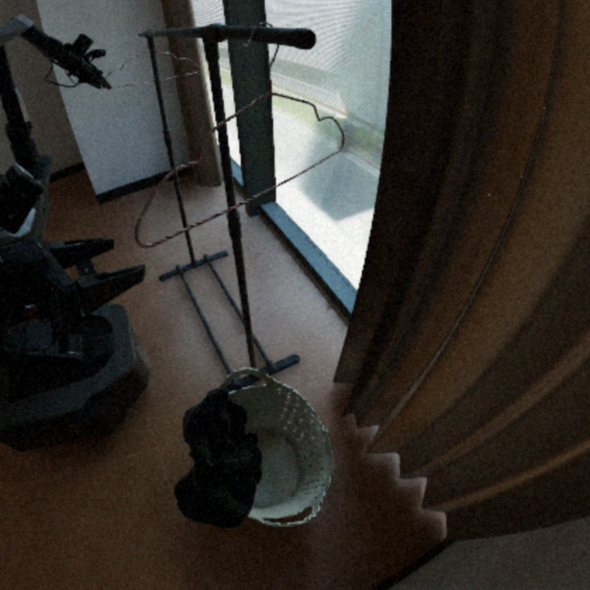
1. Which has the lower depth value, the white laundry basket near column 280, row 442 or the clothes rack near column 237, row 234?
the clothes rack
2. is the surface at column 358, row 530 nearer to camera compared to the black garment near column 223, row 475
no
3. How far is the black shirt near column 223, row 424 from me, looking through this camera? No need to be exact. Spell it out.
thirty-one inches
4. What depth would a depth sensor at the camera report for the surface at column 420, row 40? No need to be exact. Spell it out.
fifteen inches
